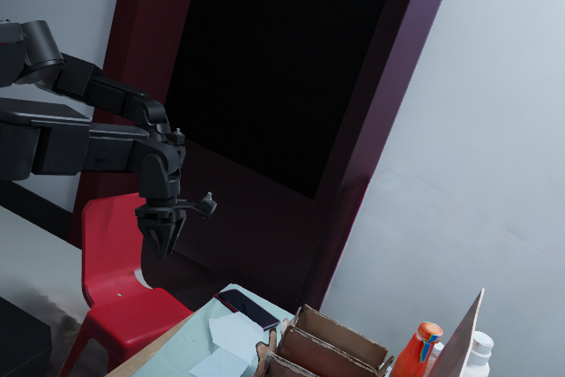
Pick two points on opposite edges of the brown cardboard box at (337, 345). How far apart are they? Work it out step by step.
True size ≈ 24.4 cm
Edge pixels: (282, 322), (387, 367)
Size in the image = √((387 − 282)² + (367 − 322)²) = 114 px
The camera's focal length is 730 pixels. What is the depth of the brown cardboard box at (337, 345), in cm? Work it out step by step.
Depth = focal length × true size ÷ size in the image = 730 × 24.4 ÷ 114 = 156.2 cm
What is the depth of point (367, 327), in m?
2.474
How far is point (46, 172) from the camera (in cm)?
118.6
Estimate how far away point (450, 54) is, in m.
2.110
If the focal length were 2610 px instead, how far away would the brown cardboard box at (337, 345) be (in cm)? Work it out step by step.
Depth = focal length × true size ÷ size in the image = 2610 × 24.4 ÷ 114 = 558.6 cm
